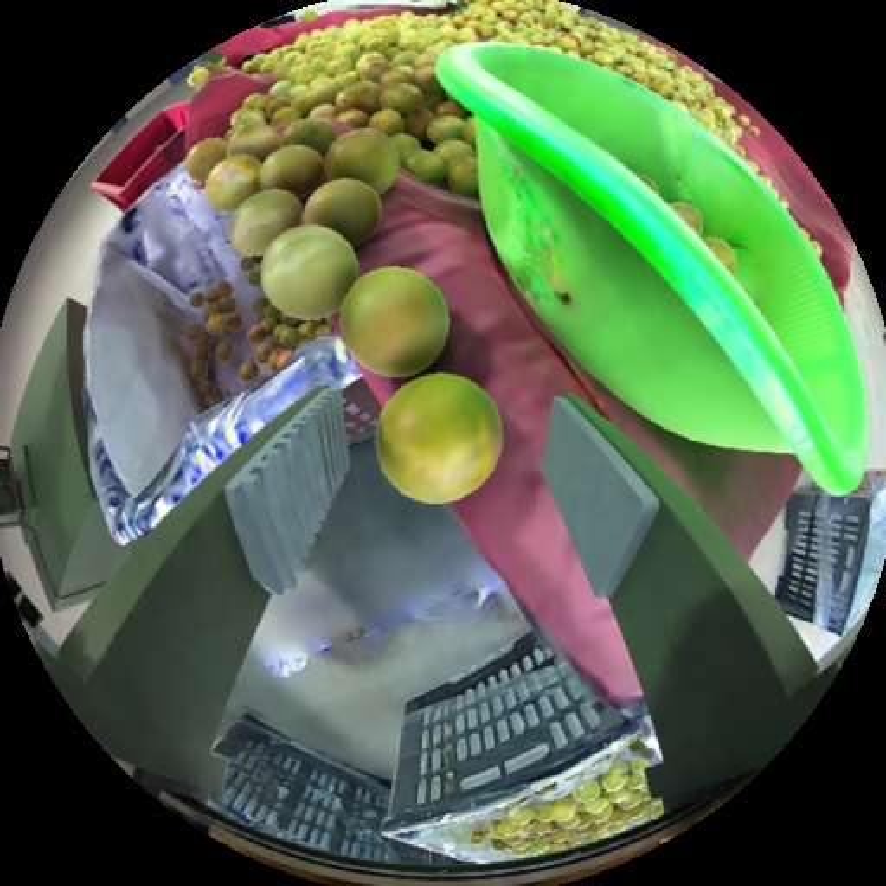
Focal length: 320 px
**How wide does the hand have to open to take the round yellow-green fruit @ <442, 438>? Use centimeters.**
3.4 cm

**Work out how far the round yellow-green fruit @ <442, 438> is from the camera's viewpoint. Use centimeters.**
7.6 cm

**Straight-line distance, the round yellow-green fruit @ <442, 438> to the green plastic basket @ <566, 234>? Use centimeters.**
6.2 cm

